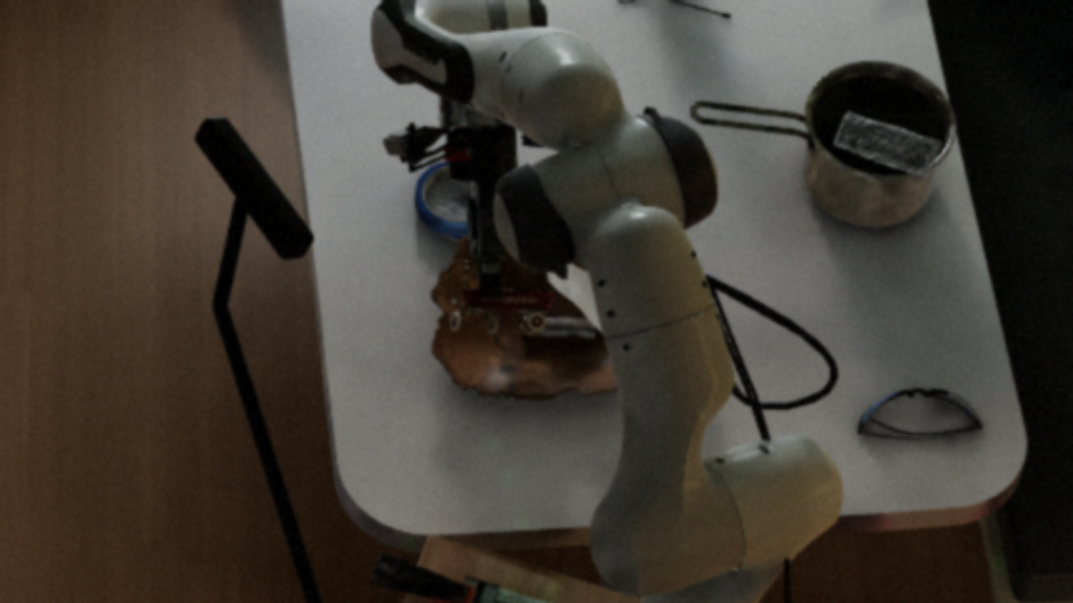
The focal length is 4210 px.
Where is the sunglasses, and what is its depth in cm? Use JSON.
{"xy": [943, 395], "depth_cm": 459.2}
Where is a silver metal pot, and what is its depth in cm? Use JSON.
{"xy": [876, 196], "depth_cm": 468.7}
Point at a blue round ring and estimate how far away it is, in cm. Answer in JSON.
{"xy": [427, 178], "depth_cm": 470.2}
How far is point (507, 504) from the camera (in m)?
4.49
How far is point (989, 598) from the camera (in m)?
5.34
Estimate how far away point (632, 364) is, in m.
3.96
